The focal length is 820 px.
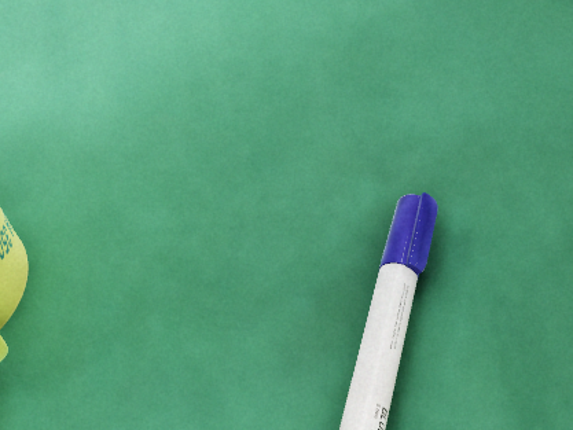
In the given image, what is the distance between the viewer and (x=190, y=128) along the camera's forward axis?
1.299 ft

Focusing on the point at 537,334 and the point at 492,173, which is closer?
the point at 537,334

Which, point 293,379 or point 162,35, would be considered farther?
point 162,35

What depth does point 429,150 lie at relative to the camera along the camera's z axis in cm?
37.4

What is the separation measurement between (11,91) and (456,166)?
237 mm

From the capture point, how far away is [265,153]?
383mm

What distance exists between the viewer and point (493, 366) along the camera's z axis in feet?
0.965

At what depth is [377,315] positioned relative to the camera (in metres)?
0.304

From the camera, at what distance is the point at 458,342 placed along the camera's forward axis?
304 millimetres

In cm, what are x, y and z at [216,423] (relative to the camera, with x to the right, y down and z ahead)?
(-2.5, 7.6, 29.6)

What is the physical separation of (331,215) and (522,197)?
79mm

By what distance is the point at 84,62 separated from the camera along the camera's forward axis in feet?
1.463

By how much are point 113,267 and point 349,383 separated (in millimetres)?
115

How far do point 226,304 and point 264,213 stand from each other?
4.8 centimetres

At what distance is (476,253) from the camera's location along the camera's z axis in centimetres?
33.1

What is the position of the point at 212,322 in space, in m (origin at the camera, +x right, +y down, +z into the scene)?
(-0.030, 0.043, 0.324)

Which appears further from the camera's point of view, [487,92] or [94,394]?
[487,92]

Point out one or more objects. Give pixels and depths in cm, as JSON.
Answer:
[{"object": "white marker", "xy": [368, 393], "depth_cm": 28.3}]
